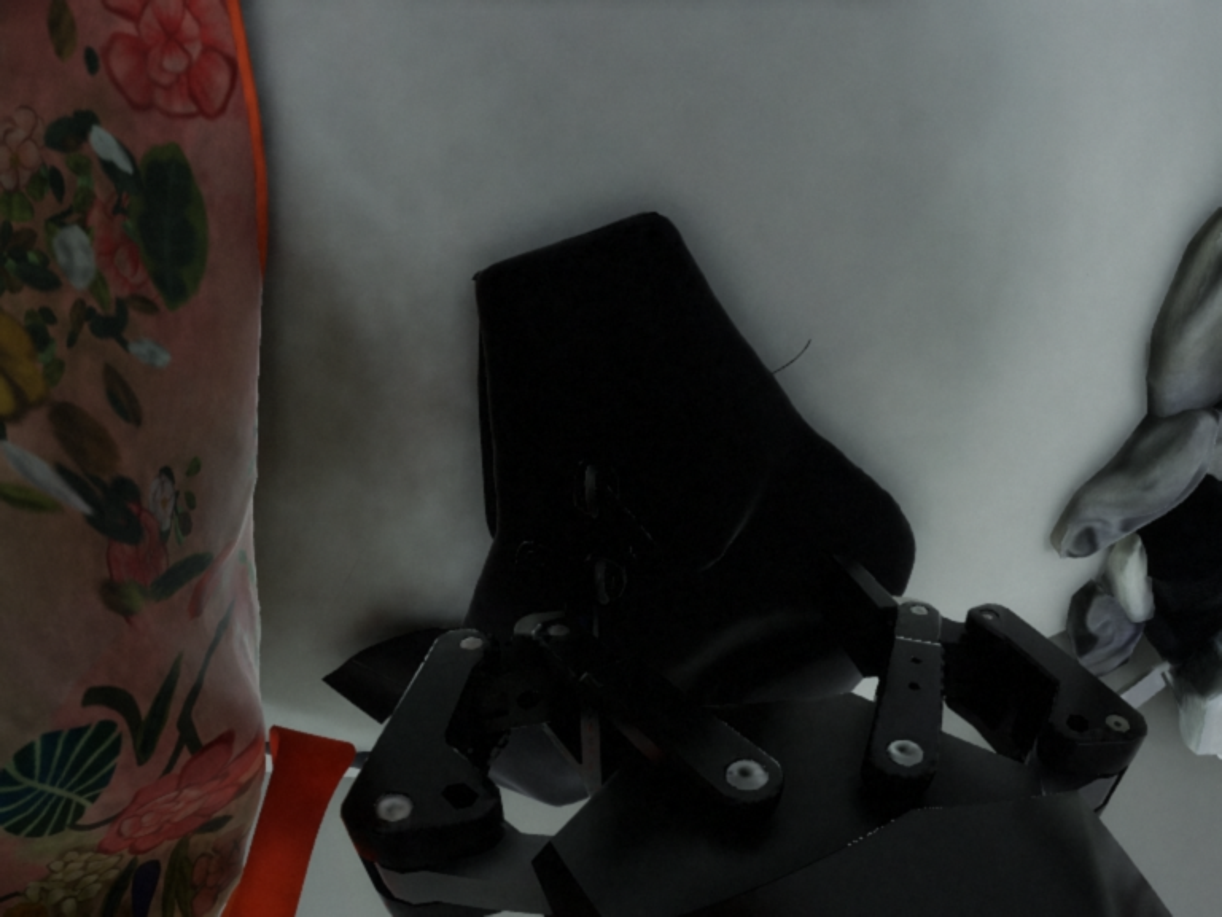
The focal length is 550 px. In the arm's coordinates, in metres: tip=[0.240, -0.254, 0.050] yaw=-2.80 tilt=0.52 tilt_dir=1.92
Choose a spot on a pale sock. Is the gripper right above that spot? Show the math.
Pale sock: pixel (1135, 589)
Where the gripper would land: (701, 516)
Error right in the image: about 0.263 m
Error up in the image: about -0.053 m
Image right, in the arm's axes = (cos(yaw), sin(yaw)) = (cos(-2.80), sin(-2.80)) = (-0.942, -0.335)
Image up, in the arm's axes = (-sin(yaw), cos(yaw)) = (0.335, -0.942)
Move = error right * image right + error up * image up = 0.263 * (-0.942, -0.335) + (-0.053) * (0.335, -0.942) = (-0.266, -0.038) m
New position = tip + move = (0.240, -0.254) + (-0.266, -0.038) = (-0.026, -0.292) m
Distance to move = sqrt((-0.266)^2 + (-0.038)^2) = 0.269 m
Lined up (within 0.02 m)? 0.269 >= 0.02, so no
